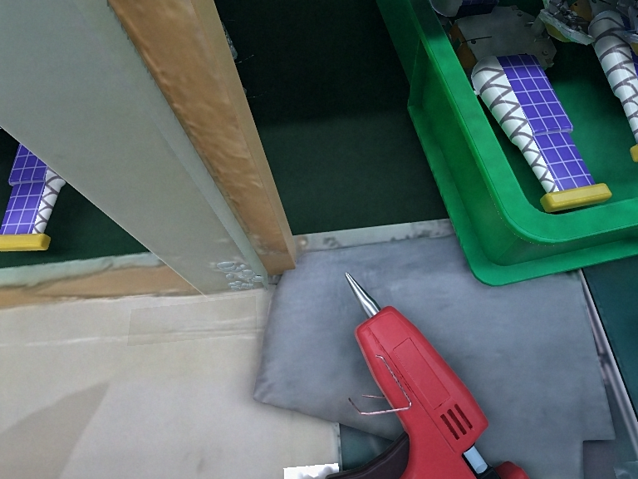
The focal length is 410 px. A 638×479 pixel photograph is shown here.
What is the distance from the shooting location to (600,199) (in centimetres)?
23.8

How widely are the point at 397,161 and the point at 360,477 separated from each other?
211 mm

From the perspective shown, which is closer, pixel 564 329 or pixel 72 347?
pixel 564 329

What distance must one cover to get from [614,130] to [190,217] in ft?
0.97

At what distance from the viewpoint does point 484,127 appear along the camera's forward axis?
8.05 inches

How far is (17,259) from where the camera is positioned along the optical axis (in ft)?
0.99

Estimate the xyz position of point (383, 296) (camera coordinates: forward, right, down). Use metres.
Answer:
(0.253, 0.040, 0.035)

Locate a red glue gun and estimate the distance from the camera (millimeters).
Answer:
[406, 383], 200 millimeters

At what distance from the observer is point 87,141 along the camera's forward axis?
0.388 ft

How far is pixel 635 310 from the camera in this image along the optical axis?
0.797 feet

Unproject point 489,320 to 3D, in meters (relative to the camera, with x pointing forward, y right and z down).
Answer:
(0.242, 0.101, 0.048)

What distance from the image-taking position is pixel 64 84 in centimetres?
9.9

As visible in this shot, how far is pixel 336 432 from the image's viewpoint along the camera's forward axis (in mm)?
228

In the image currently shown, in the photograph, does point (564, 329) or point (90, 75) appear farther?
point (564, 329)

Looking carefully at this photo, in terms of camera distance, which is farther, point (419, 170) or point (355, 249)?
point (419, 170)

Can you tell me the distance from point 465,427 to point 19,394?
0.26 metres

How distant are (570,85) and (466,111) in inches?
6.27

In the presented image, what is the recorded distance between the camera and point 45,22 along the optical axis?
0.276 ft
